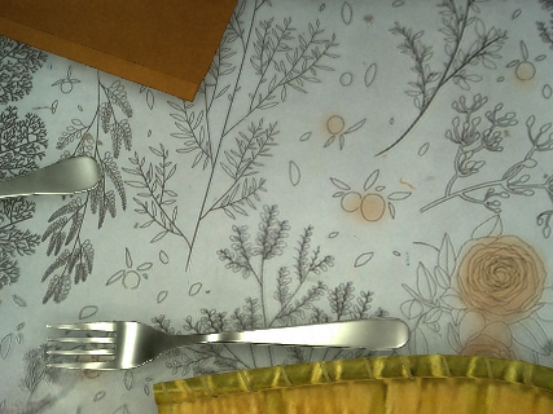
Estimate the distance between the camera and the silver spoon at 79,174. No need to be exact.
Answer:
88 centimeters
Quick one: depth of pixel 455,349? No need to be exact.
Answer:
85 centimeters
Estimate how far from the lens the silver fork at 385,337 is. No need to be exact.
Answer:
85 centimeters
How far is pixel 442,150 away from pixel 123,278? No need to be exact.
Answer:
16 centimeters
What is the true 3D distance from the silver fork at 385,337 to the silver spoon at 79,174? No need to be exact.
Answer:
16 centimeters
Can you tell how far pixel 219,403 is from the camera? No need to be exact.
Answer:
82 centimeters
